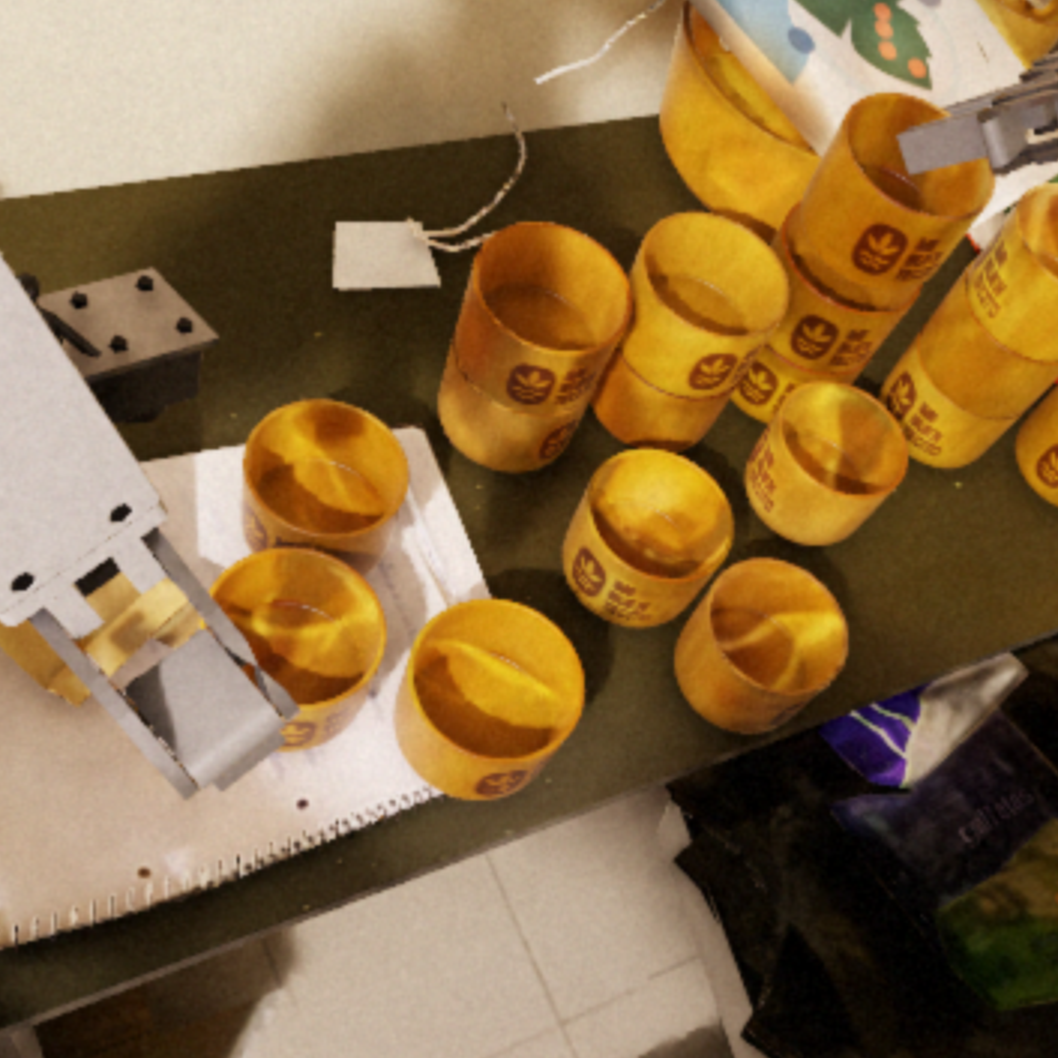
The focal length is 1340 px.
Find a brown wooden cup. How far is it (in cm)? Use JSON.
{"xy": [331, 484], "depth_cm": 72.2}
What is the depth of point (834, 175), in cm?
70.4
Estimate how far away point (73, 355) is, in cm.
28.4
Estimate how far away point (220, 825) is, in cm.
63.8
